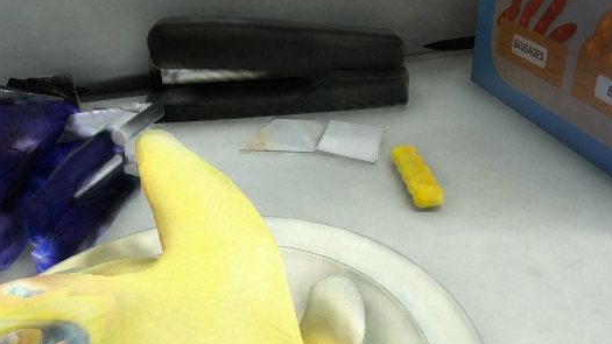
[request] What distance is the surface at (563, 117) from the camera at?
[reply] 31.0 centimeters
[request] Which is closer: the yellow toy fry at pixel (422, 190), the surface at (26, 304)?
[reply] the surface at (26, 304)
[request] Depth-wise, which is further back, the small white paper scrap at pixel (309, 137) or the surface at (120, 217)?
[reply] the small white paper scrap at pixel (309, 137)
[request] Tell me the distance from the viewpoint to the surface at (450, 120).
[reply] 34.9 centimeters
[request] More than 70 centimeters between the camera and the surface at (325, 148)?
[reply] no
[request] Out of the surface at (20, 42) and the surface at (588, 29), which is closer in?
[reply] the surface at (588, 29)
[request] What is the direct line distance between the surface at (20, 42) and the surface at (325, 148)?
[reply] 21.1 centimeters
